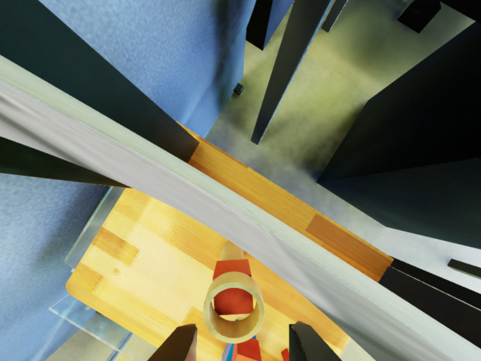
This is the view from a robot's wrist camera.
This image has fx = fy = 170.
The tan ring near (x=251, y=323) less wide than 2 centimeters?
no
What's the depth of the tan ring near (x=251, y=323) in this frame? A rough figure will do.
The camera depth at the tan ring near (x=251, y=323) is 12 centimeters.
